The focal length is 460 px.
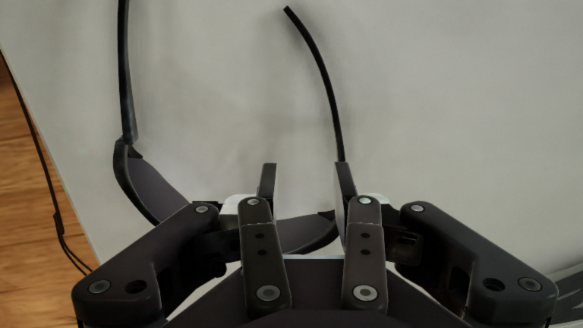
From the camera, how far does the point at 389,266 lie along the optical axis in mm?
318

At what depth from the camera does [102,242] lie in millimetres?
311

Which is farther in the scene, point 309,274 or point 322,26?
point 322,26

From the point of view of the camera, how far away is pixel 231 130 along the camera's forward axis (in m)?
0.28

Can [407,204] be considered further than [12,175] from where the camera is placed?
No

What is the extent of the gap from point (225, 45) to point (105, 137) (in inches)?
3.66

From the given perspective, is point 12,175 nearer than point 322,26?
No

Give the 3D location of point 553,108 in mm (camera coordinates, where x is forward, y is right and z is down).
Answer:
(268, 151, -32)

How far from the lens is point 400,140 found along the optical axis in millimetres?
277

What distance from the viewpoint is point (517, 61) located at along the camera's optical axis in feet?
0.84

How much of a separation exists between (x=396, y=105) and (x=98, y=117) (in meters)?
0.17

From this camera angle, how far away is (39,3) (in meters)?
0.24

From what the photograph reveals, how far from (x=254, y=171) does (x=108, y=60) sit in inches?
4.10

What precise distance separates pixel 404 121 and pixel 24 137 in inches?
40.28

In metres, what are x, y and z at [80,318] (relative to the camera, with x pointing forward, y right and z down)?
(0.127, -0.058, 0.042)

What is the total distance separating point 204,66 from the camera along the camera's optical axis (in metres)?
0.26

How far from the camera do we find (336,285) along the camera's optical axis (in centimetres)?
13.2

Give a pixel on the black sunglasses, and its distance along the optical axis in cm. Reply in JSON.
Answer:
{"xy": [155, 202], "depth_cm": 27.3}
